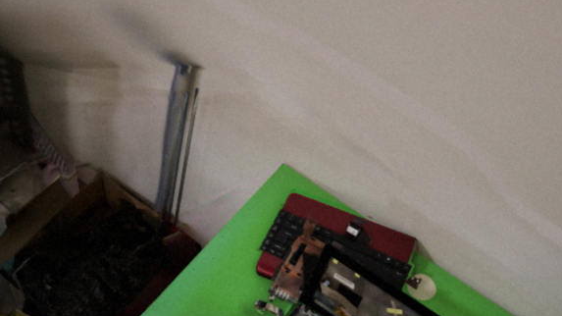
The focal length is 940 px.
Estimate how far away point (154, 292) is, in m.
2.69
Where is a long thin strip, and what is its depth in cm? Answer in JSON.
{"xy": [184, 117], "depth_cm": 211.3}
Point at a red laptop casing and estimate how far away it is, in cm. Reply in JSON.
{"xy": [337, 223], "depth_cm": 198.5}
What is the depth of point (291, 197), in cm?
200.9
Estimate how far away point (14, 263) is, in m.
2.42
